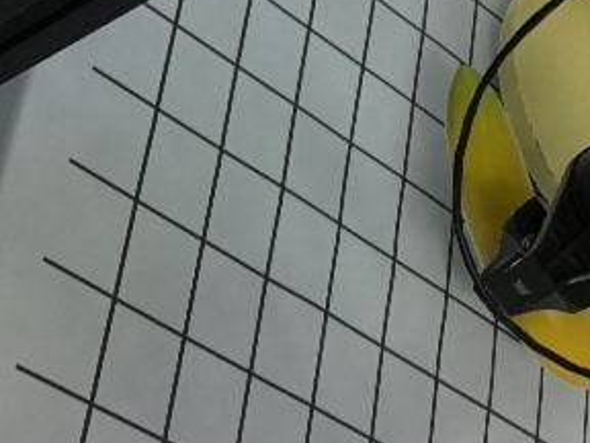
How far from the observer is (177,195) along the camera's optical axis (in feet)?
2.37

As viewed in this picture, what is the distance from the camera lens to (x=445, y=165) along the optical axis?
0.87m

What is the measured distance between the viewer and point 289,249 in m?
0.77

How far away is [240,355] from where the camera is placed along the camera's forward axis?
2.375 feet

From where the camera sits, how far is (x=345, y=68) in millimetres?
833

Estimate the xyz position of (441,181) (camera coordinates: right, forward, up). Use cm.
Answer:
(7.7, 86.4, 2.1)

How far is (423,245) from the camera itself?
83.7 centimetres

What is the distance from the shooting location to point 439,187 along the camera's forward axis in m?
0.86

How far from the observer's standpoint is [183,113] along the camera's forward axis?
74.0 cm

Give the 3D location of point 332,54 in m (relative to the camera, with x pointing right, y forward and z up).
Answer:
(0.019, 0.829, 0.085)

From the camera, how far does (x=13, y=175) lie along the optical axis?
2.168 ft

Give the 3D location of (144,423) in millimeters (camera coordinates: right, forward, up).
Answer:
(-62, 674, -83)
